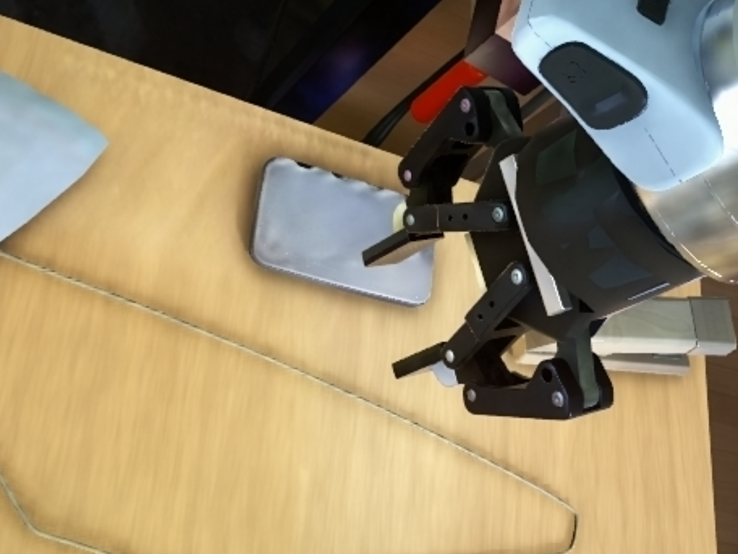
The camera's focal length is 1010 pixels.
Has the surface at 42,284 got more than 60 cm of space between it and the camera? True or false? False
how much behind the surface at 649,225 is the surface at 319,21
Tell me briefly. Roughly 82.3 cm farther from the camera.
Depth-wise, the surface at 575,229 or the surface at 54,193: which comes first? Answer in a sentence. The surface at 575,229 sits closer.
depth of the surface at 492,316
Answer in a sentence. I'd estimate 39.9 cm.
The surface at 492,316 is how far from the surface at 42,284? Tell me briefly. About 21.5 cm, straight-line.
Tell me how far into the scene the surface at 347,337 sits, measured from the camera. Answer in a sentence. It's 54.6 cm away.
